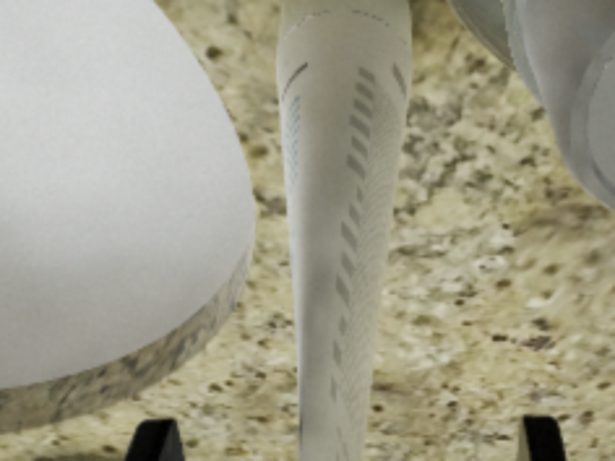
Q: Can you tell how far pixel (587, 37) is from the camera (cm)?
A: 7.6cm
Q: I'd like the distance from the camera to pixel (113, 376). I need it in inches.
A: 16.9in
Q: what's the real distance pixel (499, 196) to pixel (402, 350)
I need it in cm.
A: 9.8cm
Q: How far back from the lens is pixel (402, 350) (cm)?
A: 37.3cm
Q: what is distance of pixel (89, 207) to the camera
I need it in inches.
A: 19.7in
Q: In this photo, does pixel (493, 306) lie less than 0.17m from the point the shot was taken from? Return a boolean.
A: false
